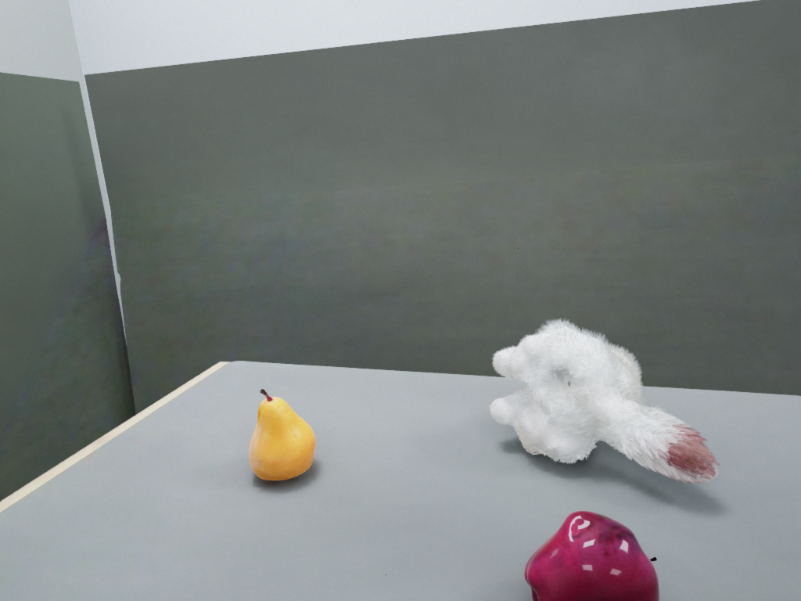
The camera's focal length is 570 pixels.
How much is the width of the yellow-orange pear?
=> ~0.067 m
